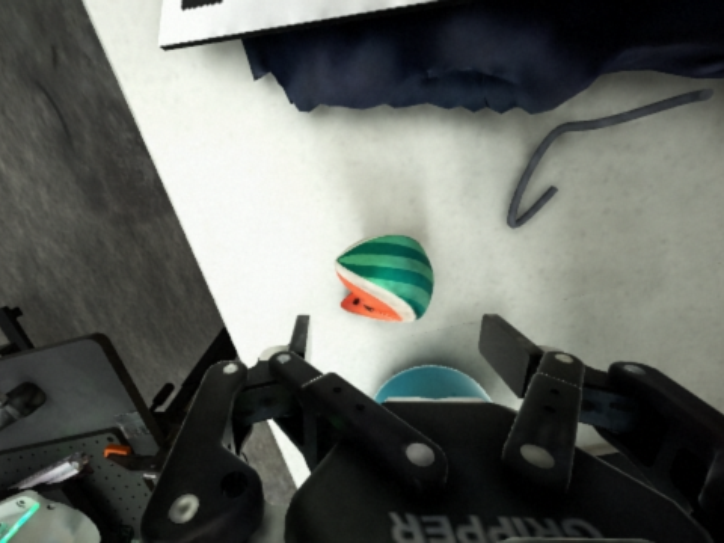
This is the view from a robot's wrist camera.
<question>Measure how far the spot at pixel (5, 79) and the watermelon plush at (379, 266) are from each other. I need it in centimeters.</question>
<answer>153.3</answer>
<question>Which lies at the greater depth: the watermelon plush at (379, 266) or the spot at pixel (619, 145)?</question>
<answer>spot at pixel (619, 145)</answer>
<question>Find how much deeper the spot at pixel (5, 79) is than the spot at pixel (222, 160) in this image. I need it in centimeters.</question>
<answer>63.5</answer>
<question>Find the distance between the spot at pixel (177, 236) and the camera. I need it in centimeters.</question>
<answer>107.4</answer>
<question>Please report the distance between the lens and the spot at pixel (604, 397). I need it in centimeters.</question>
<answer>11.4</answer>
<question>What distance separates the spot at pixel (94, 42) from the camera? I need it in centimeters.</question>
<answer>86.1</answer>
<question>How far does the camera sit from the spot at pixel (579, 356)? I need it in centimeters.</question>
<answer>30.3</answer>
